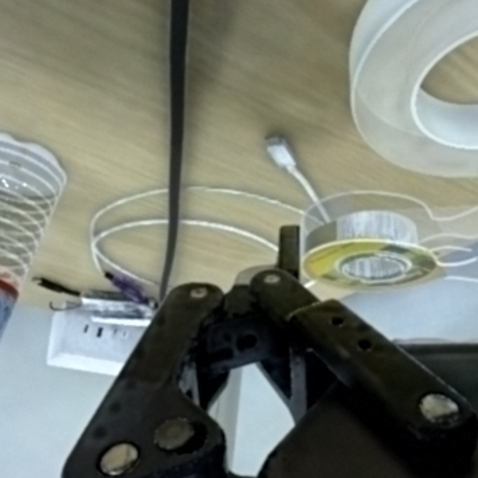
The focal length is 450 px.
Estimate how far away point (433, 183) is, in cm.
30.5
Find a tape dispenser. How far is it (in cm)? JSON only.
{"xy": [359, 226], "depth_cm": 15.7}
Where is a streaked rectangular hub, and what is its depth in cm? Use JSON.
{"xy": [120, 300], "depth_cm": 50.4}
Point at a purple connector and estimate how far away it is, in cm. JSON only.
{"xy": [133, 289], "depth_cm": 47.9}
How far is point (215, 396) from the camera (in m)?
0.112
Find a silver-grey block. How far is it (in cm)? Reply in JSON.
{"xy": [147, 310], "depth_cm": 50.9}
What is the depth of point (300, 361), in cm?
9.8
